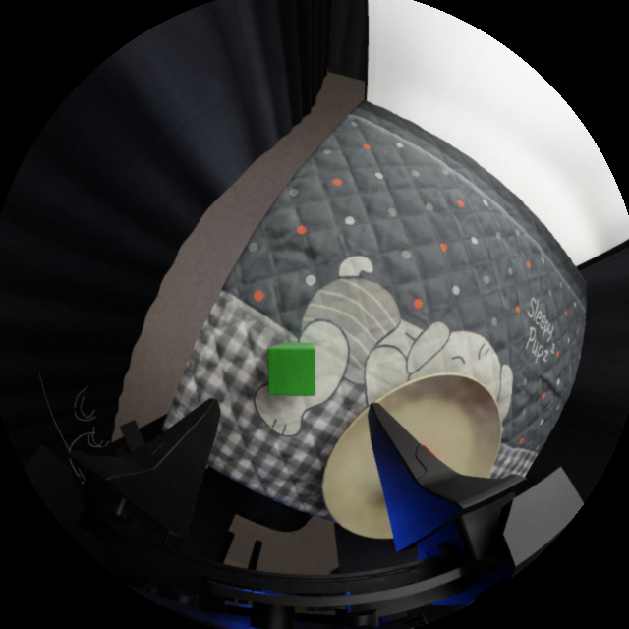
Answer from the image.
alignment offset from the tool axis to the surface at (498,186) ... right 27 cm, up 18 cm
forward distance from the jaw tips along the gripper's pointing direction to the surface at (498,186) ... 18 cm
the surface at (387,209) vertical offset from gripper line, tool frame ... up 11 cm
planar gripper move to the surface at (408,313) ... right 10 cm, up 1 cm
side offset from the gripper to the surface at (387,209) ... right 8 cm
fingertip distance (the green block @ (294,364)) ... 3 cm
